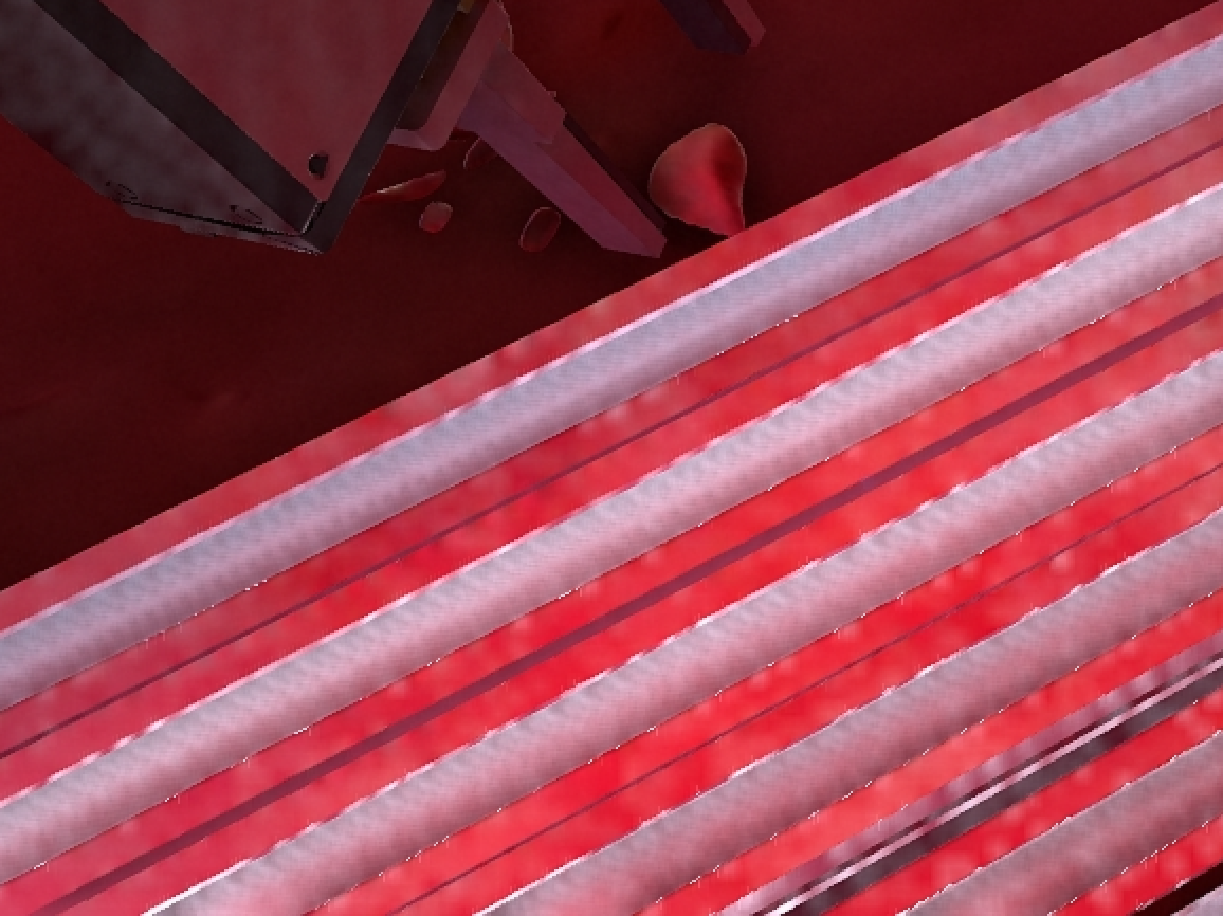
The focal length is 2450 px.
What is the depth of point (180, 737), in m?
0.410
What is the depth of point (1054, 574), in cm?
42.1
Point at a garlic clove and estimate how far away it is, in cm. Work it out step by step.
Location: (688, 195)
Opposite edges: (695, 224), (699, 129)
Size in the image = sqrt((699 - 695)**2 + (224 - 129)**2) = 95 px
Actual size ~ 1.9 cm
Depth = focal length * actual size / size in the image = 2450 * 1.9 / 95 = 49.0 cm
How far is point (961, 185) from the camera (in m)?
0.458
